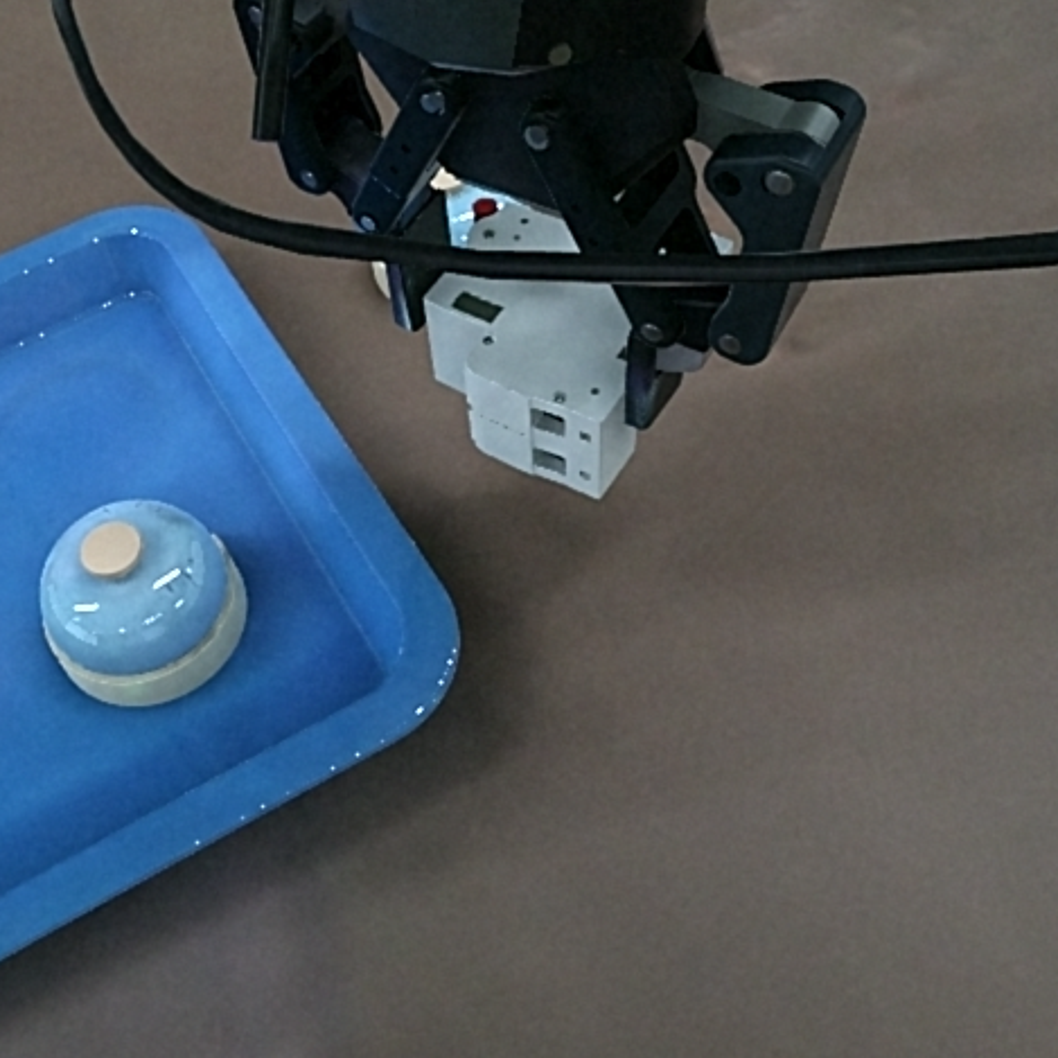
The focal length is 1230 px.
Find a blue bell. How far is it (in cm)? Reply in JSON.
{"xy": [152, 616], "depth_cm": 37.9}
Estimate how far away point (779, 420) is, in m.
0.435
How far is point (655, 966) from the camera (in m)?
0.340
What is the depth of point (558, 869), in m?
0.359
